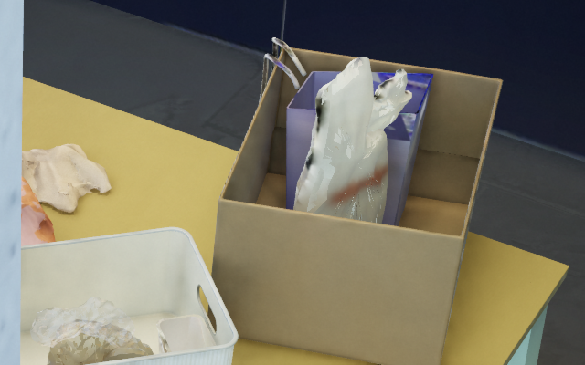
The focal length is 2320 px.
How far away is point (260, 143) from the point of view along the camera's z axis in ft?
12.21

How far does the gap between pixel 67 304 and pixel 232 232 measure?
0.955ft

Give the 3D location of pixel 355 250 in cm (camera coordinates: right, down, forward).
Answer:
(9.3, 10.1, 343.1)

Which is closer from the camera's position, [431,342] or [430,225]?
[431,342]

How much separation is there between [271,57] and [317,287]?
446 mm

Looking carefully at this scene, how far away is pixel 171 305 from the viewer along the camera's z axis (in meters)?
3.59

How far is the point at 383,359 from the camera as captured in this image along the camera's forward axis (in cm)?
353.9

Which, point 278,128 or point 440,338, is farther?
point 278,128

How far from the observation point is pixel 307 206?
3.48 meters

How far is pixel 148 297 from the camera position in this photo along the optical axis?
3.58 meters

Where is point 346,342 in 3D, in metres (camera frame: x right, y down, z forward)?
(0.083, 0.245, 3.533)

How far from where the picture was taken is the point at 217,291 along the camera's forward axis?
3402mm

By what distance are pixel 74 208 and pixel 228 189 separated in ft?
1.38

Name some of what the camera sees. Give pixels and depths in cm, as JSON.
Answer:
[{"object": "cream white clothing", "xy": [76, 173], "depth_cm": 385.7}]

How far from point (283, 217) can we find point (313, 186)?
0.266 feet

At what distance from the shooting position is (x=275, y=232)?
11.271 feet

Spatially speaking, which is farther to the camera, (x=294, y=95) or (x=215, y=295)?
(x=294, y=95)

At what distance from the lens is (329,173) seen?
3.46m
